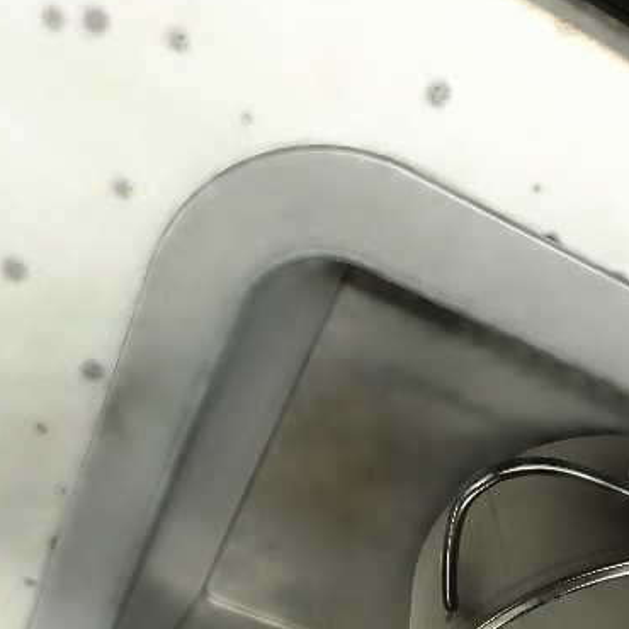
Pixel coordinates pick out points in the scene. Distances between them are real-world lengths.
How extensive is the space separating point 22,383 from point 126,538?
3.1 centimetres

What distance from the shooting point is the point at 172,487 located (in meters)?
0.088

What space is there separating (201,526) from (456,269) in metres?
0.095

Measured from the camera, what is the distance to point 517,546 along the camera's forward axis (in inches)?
4.07

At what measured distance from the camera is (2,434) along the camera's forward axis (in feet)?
0.302

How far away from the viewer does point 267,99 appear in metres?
0.068

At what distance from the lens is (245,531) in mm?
172

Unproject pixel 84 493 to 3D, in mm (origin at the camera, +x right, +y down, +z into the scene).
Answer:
(-36, 30, 90)

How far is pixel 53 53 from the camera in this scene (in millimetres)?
73

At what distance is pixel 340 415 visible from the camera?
15.3 cm

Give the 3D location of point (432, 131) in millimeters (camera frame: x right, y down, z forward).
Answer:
(17, -24, 65)

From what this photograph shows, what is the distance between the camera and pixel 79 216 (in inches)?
3.09

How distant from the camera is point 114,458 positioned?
8.7cm

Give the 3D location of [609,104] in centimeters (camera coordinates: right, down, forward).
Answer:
(4.0, -2.8, 5.9)
